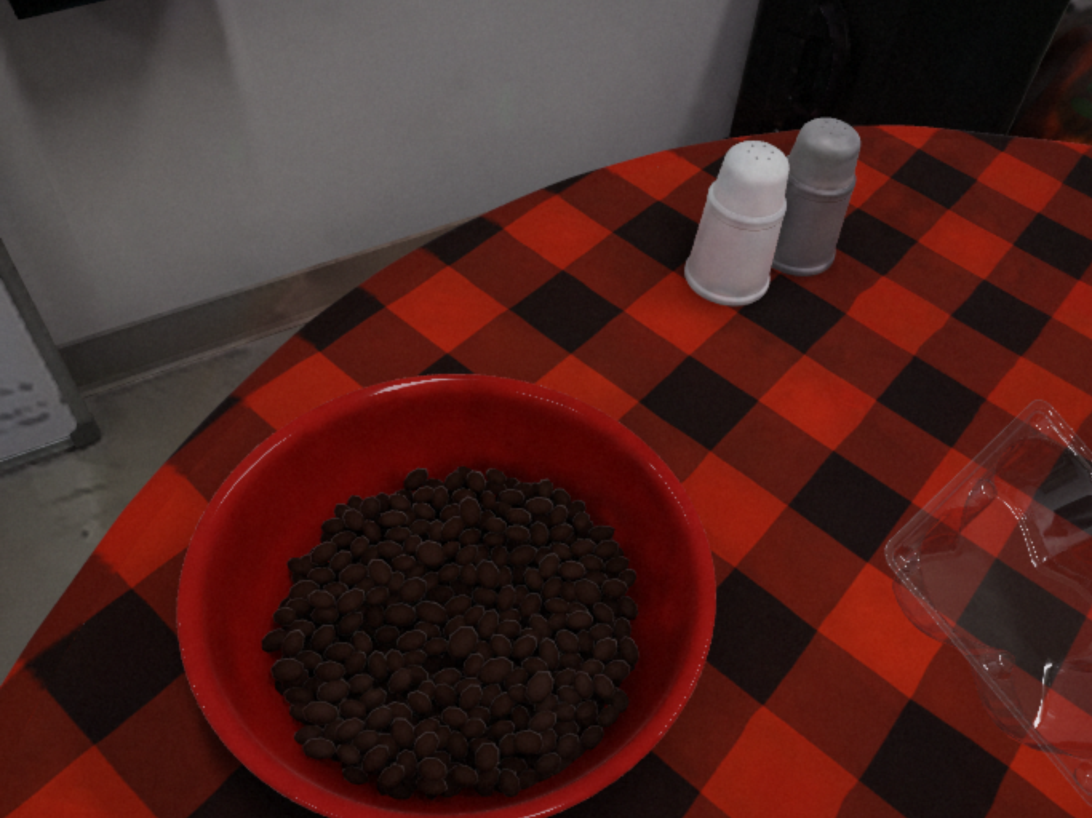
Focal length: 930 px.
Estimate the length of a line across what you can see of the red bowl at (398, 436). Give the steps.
Actual size ≈ 16.1 cm
Opposite edges: (177, 605), (715, 605)
Apparent size = 715 - 177 = 538 px
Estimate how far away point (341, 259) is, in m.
1.38
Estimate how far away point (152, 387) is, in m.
1.31
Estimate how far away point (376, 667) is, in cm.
30.5
